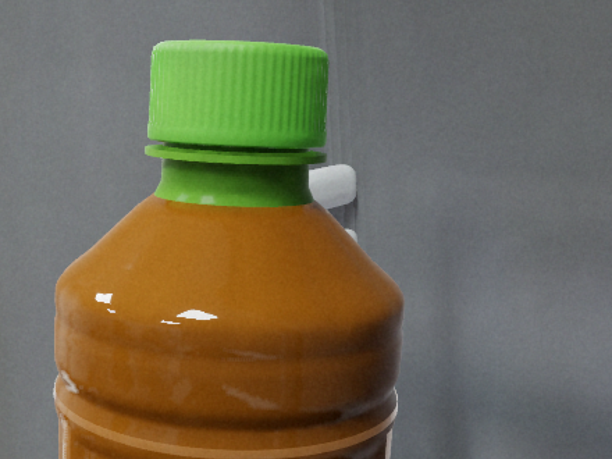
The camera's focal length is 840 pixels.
the surface at (0,93) distance from lens:
242 mm
the surface at (96,137) distance to camera:
271 mm
the surface at (192,306) depth estimate:
120 mm
measured depth of the surface at (66,224):
263 mm
the surface at (426,196) depth:
361 mm
the surface at (95,50) depth value:
268 mm
depth of the surface at (64,86):
260 mm
